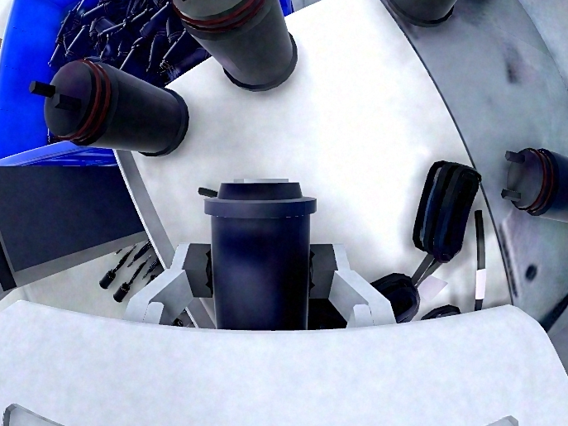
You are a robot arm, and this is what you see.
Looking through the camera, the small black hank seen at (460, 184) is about 13 centimetres away.
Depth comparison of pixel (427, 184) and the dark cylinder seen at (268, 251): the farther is pixel (427, 184).
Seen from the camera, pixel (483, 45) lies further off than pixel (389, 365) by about 7 centimetres.
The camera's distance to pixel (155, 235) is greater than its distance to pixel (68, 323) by 11 centimetres.
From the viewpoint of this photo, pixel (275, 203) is 10 centimetres away.
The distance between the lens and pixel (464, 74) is 15 centimetres.
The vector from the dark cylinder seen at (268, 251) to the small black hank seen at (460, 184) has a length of 11 centimetres.
